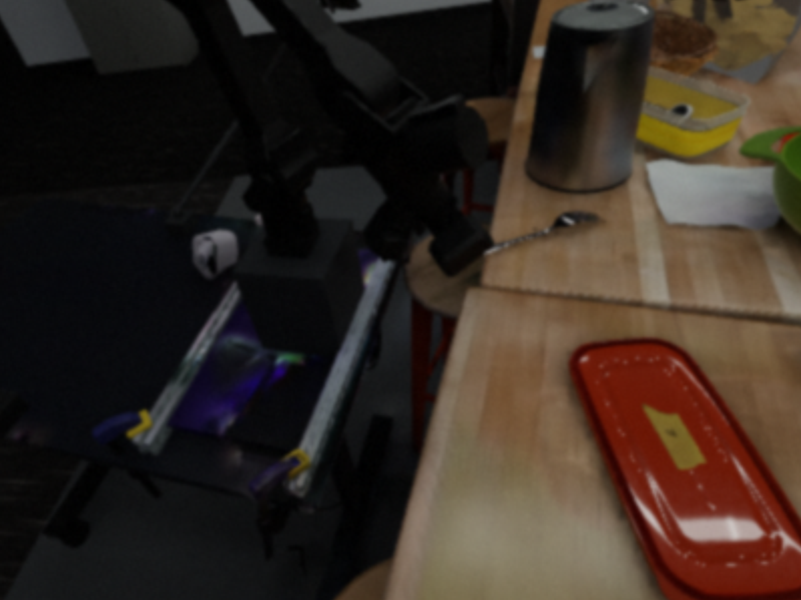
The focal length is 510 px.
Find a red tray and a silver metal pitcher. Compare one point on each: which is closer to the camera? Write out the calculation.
Red tray: at (687, 446), depth: about 42.2 cm
Silver metal pitcher: at (609, 37), depth: about 60.2 cm
Comparison: 42.2 < 60.2
Closer: red tray
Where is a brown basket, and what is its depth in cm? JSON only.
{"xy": [673, 47], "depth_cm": 95.4}
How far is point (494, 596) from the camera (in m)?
0.375
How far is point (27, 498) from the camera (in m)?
1.603
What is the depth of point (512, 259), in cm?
64.8
